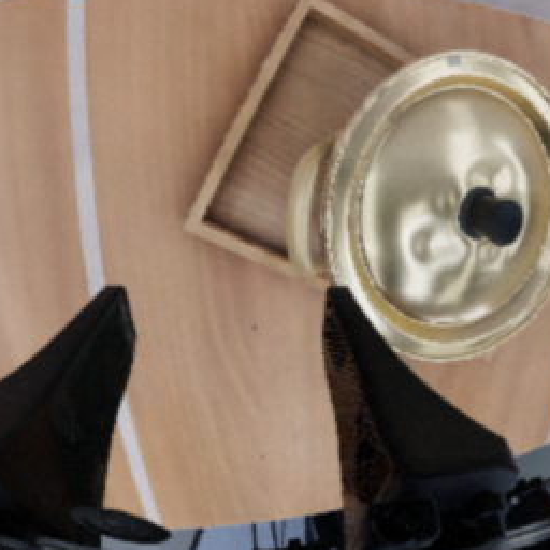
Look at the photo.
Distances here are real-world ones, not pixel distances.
point-to-point distance point <510, 374>–point <364, 185> = 0.282 metres
the gold pot lid at <415, 252> z distance from camera = 0.203 metres
point <422, 185> depth estimate = 0.192 metres
nearer to lens (point <374, 441> / point <181, 349>) = point <374, 441>
estimated depth of point <364, 185> = 0.195 metres
